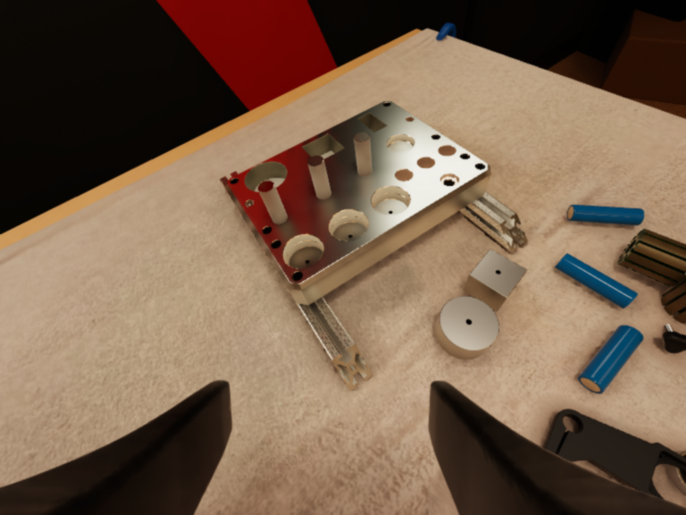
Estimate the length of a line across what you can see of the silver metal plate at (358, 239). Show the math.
Physical size ≈ 24.4 cm
Opposite edges: (284, 285), (484, 161)
Size in pixels = sqrt((484 - 284)^2 + (285 - 161)^2) = 235 px
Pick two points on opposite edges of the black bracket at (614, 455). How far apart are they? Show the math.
Physical size ≈ 3.3 cm
Opposite edges: (608, 474), (624, 431)
Size in pixels = sqrt((624 - 608)^2 + (474 - 431)^2) = 46 px
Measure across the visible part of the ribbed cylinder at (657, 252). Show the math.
Physical size ≈ 4.0 cm
Opposite edges: (647, 277), (665, 236)
Size in pixels = sqrt((665 - 647)^2 + (277 - 236)^2) = 45 px
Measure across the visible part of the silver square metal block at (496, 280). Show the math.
Physical size ≈ 3.8 cm
Opposite edges: (476, 266), (511, 291)
Size in pixels = sqrt((511 - 476)^2 + (291 - 266)^2) = 43 px
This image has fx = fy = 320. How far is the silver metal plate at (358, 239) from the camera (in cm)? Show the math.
Depth = focal length * physical size / size in pixels = 320 * 24.4 / 235 = 33.2 cm
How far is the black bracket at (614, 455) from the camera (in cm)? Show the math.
Depth = focal length * physical size / size in pixels = 320 * 3.3 / 46 = 23.0 cm
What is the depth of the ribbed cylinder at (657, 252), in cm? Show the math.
Depth = focal length * physical size / size in pixels = 320 * 4.0 / 45 = 28.4 cm
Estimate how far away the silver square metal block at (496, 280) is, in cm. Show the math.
Depth = focal length * physical size / size in pixels = 320 * 3.8 / 43 = 28.3 cm
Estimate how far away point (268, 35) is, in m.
0.852
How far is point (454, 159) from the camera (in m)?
0.347
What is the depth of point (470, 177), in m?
0.329
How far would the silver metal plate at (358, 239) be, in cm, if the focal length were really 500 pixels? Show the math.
Depth = focal length * physical size / size in pixels = 500 * 24.4 / 235 = 51.9 cm
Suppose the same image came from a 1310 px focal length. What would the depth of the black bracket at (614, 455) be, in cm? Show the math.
Depth = focal length * physical size / size in pixels = 1310 * 3.3 / 46 = 94.0 cm
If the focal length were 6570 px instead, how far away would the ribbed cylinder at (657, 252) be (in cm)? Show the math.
Depth = focal length * physical size / size in pixels = 6570 * 4.0 / 45 = 584.0 cm
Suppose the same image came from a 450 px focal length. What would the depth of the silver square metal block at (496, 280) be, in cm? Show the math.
Depth = focal length * physical size / size in pixels = 450 * 3.8 / 43 = 39.8 cm
